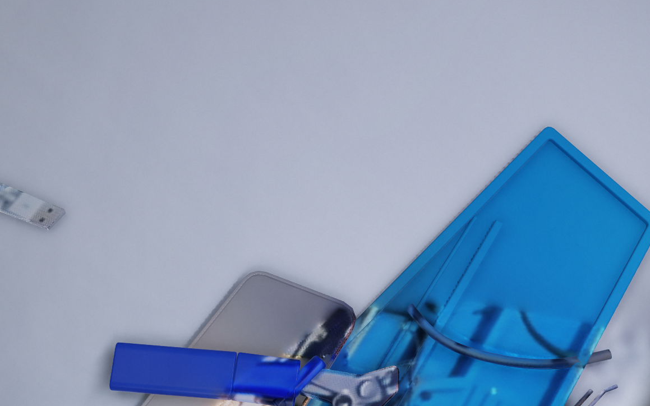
Operator: Can you tell how far the grey usb plug seen at (8, 205) is from the camera (cm)?
Robot: 54.3cm.
Operator: Can you tell how far the blue handled pliers seen at (364, 400) is from the camera (cm)?
Robot: 50.8cm.
Operator: Can you tell how far pixel (553, 206) is from the camera (cm)?
Robot: 56.6cm.
Operator: Can you tell how far pixel (552, 304) is from the camera (cm)?
Robot: 54.6cm.
Operator: Can you tell how far pixel (564, 291) is from the camera (cm)?
Robot: 54.9cm.
Operator: Can you tell how far pixel (308, 299) is from the camera (cm)?
Robot: 53.4cm.
Operator: What's the range from the camera to pixel (475, 281) (cm)?
Robot: 54.8cm.
